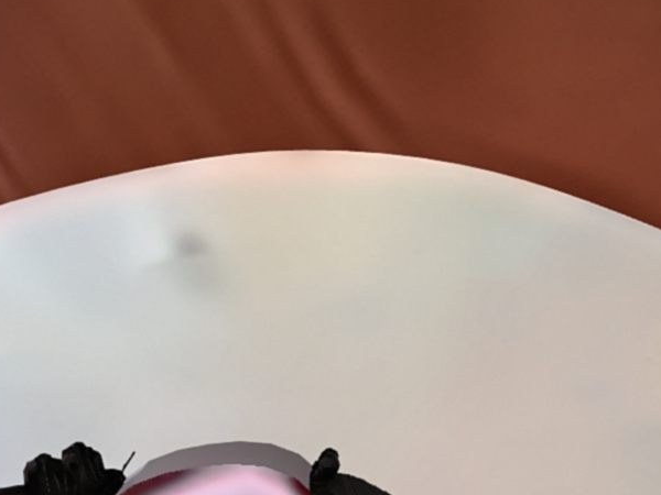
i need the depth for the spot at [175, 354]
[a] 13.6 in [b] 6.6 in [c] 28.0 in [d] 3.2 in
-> [d] 3.2 in
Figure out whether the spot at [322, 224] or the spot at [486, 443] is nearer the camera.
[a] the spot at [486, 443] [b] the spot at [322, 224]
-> [b] the spot at [322, 224]
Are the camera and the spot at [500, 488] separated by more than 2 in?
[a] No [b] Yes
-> [b] Yes
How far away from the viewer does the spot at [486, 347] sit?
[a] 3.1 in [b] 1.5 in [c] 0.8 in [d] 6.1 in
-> [a] 3.1 in
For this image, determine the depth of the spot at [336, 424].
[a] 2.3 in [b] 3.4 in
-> [b] 3.4 in
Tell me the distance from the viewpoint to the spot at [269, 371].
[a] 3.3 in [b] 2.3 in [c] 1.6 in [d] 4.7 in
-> [a] 3.3 in
